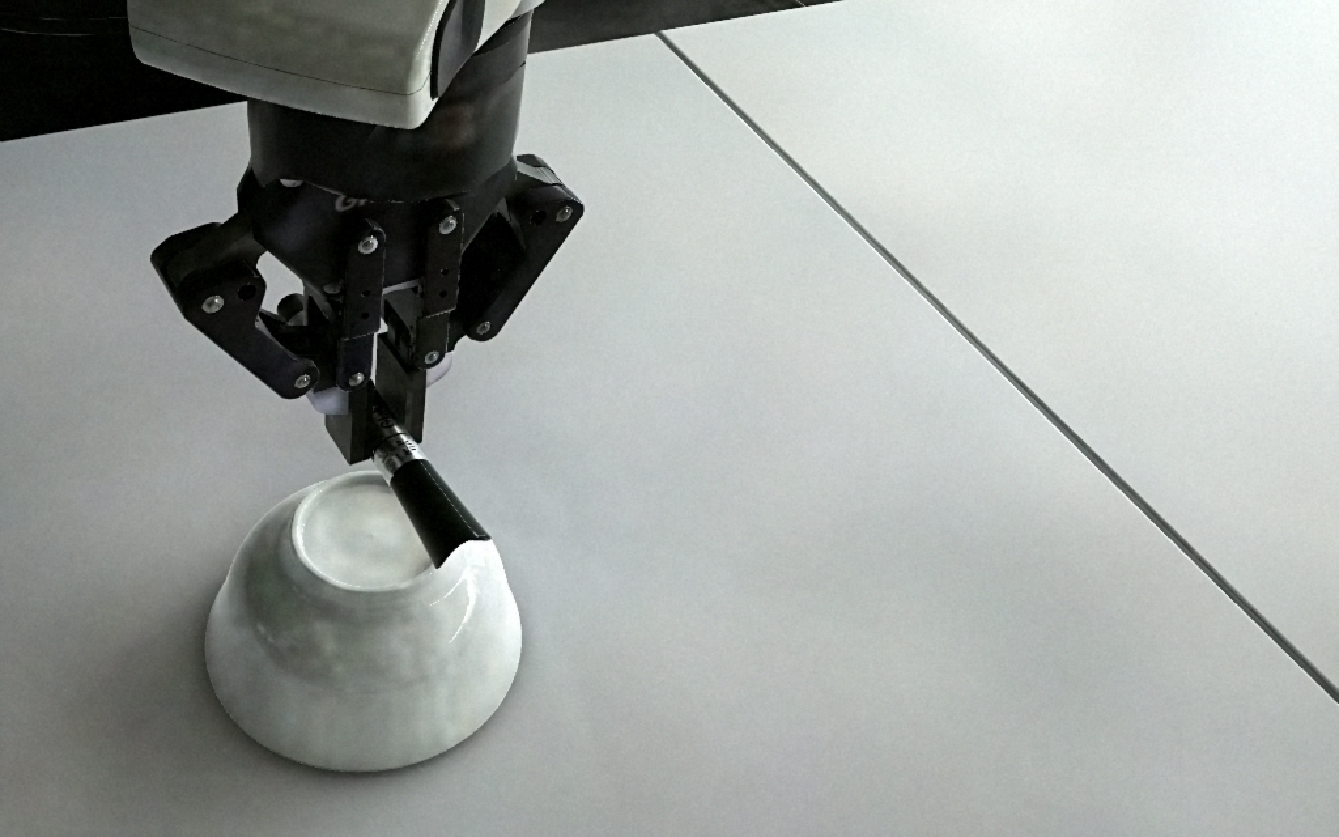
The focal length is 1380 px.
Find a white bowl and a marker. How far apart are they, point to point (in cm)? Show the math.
White bowl: at (377, 691), depth: about 50.1 cm
Marker: at (398, 445), depth: about 45.9 cm
Gap in the image plane: about 9.1 cm
Depth gap = 50.1 - 45.9 = 4.2 cm
Distance = sqrt(gap in the image plane^2 + depth gap^2) = sqrt(9.1^2 + 4.2^2) = 10.0 cm
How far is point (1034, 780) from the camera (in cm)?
57.0
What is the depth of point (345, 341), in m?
0.422
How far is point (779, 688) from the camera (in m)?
0.579
